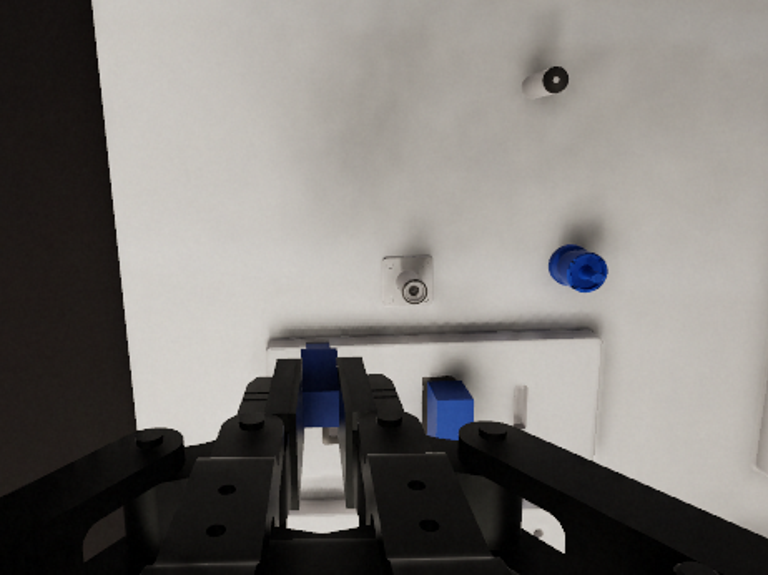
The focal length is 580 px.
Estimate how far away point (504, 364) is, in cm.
20.2
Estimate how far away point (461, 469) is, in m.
0.10
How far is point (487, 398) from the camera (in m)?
0.20
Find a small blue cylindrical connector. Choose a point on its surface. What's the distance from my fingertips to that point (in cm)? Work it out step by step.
Where the fingertips would meet: at (320, 403), depth ≈ 14.9 cm
Small blue cylindrical connector: at (587, 270), depth ≈ 18.7 cm
Ahead = object depth - fingertip depth = 18.7 - 14.9 = 3.8 cm
Right of the fingertips ≈ 8.7 cm
Down from the fingertips ≈ -3.5 cm
Distance = √(ahead² + right² + down²) = √(3.8² + 8.7² + (-3.5)²) = 10.1 cm
